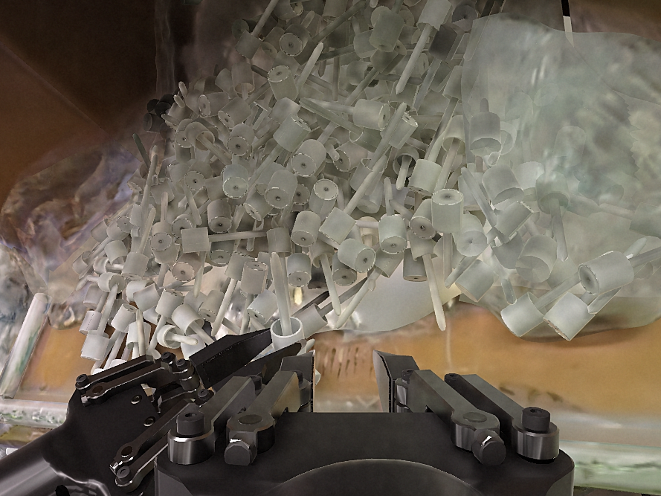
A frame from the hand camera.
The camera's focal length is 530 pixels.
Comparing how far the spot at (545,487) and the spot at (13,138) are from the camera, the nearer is the spot at (545,487).
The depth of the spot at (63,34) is 22 inches.
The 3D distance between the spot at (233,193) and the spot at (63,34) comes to 12 inches.
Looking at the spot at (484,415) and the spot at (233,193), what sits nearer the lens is the spot at (484,415).
